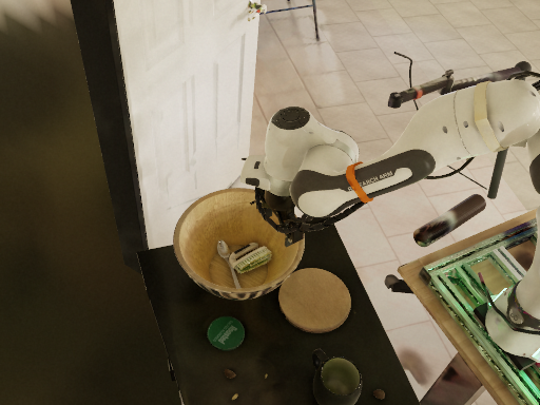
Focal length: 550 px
Q1. distance the metal spoon @ column 222, row 245 and the dark mug @ column 343, row 390
A: 1.0 feet
B: 1.6 feet
A1. B

Q2. depth of the dark mug @ column 343, row 390
A: 2.7 feet
B: 4.0 feet
A2. B

Q3. Distance of the metal spoon @ column 222, row 245 from camera < 3 feet?
A: No
B: Yes
A3. A

Q4. From the round tan board @ column 309, row 300, how far is the white brush @ column 259, row 254?
A: 0.3 feet
B: 0.9 feet
C: 0.6 feet
D: 1.6 feet
A4. C

